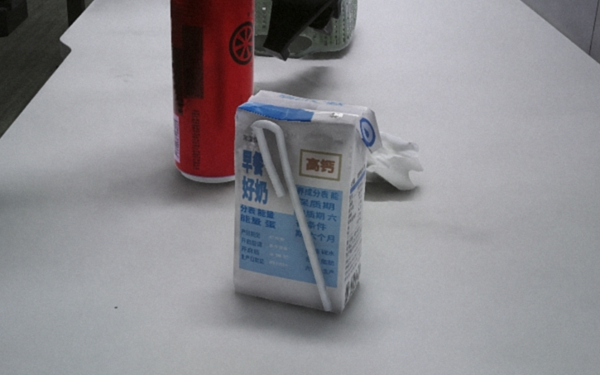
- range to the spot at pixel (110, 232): 54 cm.
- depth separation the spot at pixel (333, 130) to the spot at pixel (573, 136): 31 cm.
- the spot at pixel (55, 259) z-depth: 51 cm.
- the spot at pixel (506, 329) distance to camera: 46 cm.
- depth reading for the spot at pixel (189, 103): 59 cm.
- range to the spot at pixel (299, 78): 86 cm.
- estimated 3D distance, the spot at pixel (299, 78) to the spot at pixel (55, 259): 41 cm.
